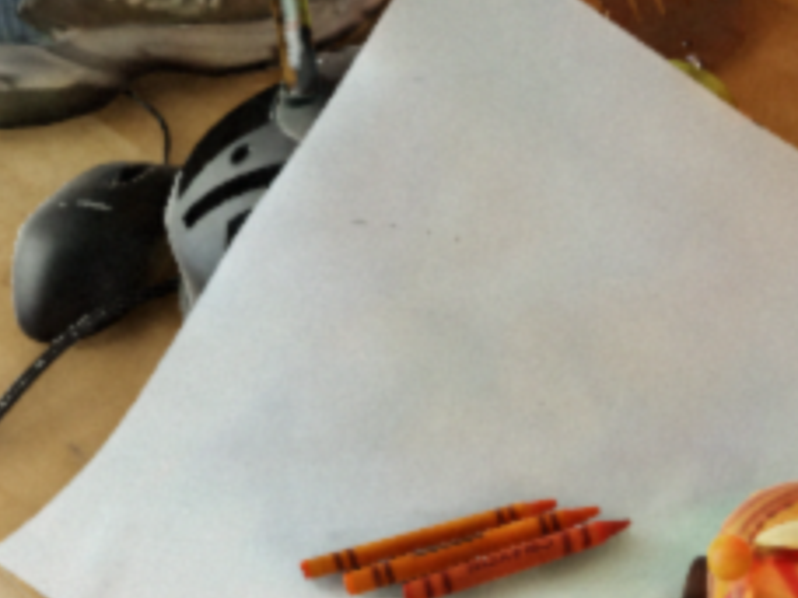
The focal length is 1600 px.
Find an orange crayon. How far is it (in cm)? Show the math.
Location: (523, 533)
Opposite edges: (346, 585), (598, 510)
Size in the image = √((598 − 346)² + (585 − 510)²) = 263 px
Physical size ≈ 8.6 cm
Distance from the camera = focal length × physical size ÷ size in the image = 1600 × 8.6 ÷ 263 = 52.3 cm
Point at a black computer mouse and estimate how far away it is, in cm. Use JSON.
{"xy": [103, 260], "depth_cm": 63.2}
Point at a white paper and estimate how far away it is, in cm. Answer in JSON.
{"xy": [547, 103], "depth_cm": 54.9}
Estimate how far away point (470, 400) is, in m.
0.551
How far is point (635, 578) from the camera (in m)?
0.517
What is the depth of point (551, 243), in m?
0.551
